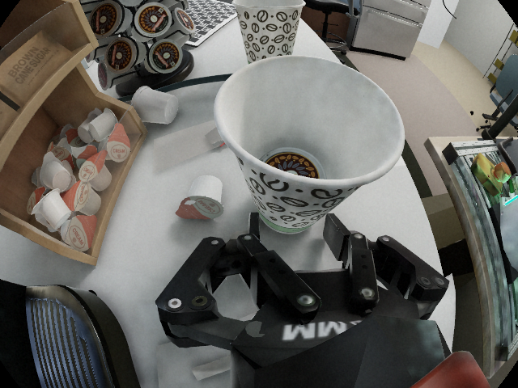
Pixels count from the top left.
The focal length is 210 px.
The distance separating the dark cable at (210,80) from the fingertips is 0.191 metres.
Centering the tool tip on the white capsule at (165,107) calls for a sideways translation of 0.129 metres left.
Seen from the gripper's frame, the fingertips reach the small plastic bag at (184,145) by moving 0.106 metres left, 0.058 metres up and 0.071 metres forward.
